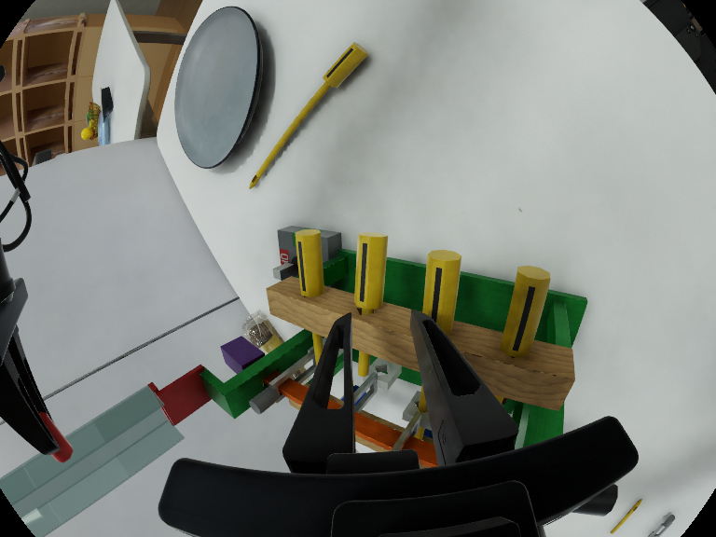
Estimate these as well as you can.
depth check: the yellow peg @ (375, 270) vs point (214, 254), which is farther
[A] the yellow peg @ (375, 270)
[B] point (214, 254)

[B] point (214, 254)

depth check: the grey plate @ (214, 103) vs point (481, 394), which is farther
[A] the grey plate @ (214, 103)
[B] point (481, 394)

[A] the grey plate @ (214, 103)

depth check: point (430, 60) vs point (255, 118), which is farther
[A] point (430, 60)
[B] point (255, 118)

[B] point (255, 118)

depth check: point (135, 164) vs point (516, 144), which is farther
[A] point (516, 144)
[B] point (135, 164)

[B] point (135, 164)

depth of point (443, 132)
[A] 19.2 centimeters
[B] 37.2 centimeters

[A] 19.2 centimeters

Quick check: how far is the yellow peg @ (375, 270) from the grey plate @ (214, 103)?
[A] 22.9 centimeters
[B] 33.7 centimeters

[B] 33.7 centimeters

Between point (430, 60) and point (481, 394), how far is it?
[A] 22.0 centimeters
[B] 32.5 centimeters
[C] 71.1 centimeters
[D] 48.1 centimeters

[A] 22.0 centimeters

